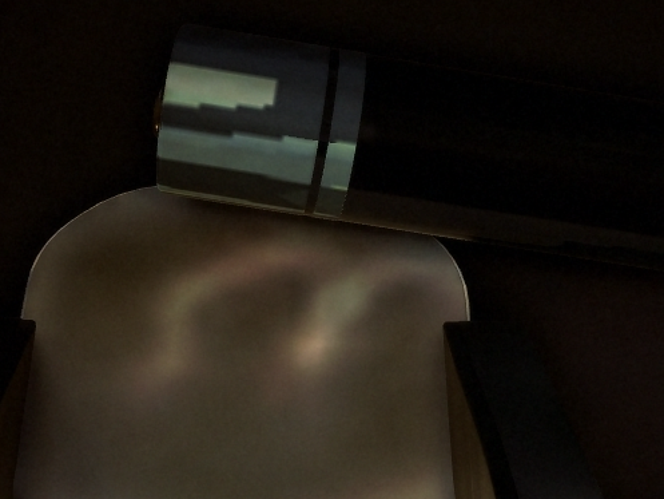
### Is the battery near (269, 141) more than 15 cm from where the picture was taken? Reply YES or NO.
NO.

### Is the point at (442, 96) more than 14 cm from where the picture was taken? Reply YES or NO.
NO.

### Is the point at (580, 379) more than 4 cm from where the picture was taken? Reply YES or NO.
YES.

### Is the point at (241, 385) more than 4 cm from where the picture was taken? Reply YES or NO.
YES.

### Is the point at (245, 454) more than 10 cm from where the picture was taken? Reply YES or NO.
NO.

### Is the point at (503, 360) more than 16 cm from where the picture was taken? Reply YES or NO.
NO.

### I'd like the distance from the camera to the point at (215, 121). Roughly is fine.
7 cm.

